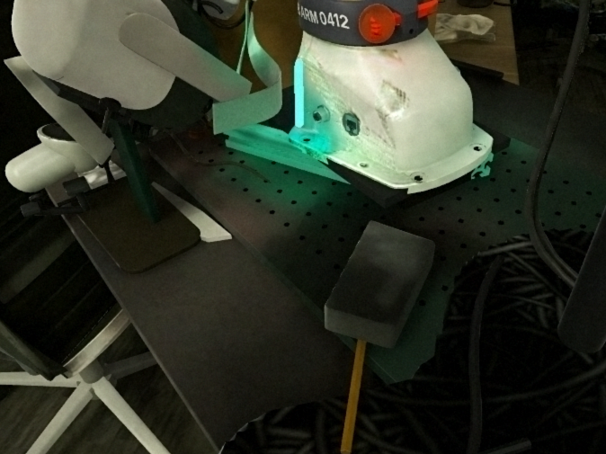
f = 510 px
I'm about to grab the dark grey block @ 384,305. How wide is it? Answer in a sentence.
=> The span of the dark grey block @ 384,305 from edge to edge is 5.9 cm.
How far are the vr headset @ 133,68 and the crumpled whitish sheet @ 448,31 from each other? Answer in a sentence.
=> From the vr headset @ 133,68 to the crumpled whitish sheet @ 448,31 it is 106.7 cm.
